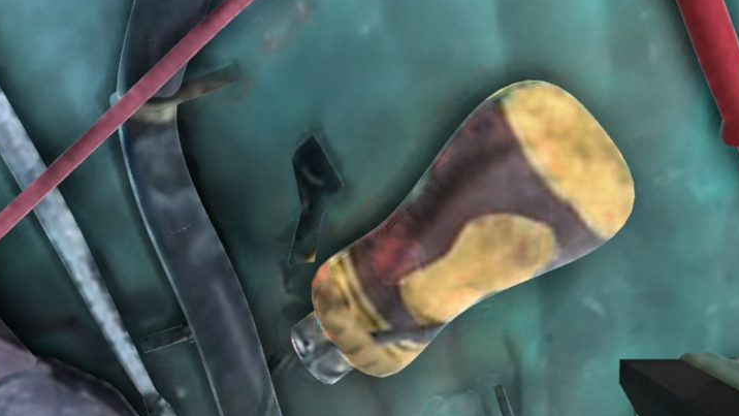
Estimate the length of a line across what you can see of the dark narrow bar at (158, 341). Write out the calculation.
Physical span ≈ 1.2 cm
Edge pixels: (141, 349), (190, 329)
Apparent span = √((190 − 141)² + (349 − 329)²) = 53 px
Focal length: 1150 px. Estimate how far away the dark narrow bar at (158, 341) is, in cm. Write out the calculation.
Depth = focal length × physical span / apparent span = 1150 × 1.2 / 53 = 26.0 cm
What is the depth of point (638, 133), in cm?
23.7
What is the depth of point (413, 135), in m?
0.230
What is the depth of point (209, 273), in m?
0.228
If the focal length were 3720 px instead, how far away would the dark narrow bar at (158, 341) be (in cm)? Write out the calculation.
Depth = focal length × physical span / apparent span = 3720 × 1.2 / 53 = 84.2 cm
